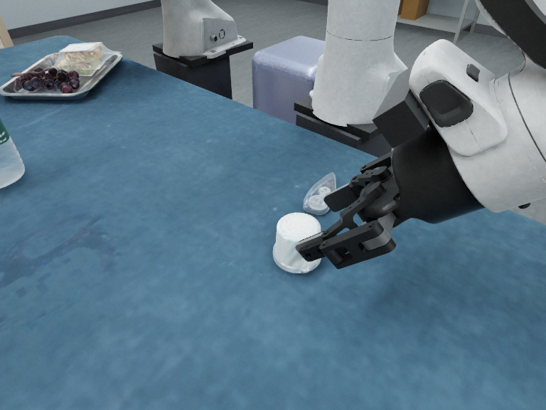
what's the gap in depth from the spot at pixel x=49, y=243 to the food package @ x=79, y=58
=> The food package @ x=79, y=58 sits deeper in the scene than the spot at pixel x=49, y=243, by 382 mm.
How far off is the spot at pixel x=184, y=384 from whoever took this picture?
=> The depth of the spot at pixel x=184, y=384 is 326 mm.
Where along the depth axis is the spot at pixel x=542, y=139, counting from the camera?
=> In camera coordinates, the spot at pixel x=542, y=139 has a depth of 222 mm.
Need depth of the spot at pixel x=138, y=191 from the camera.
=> The spot at pixel x=138, y=191 has a depth from the camera of 535 mm.
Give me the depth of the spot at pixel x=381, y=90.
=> In this image, the depth of the spot at pixel x=381, y=90 is roughly 632 mm.
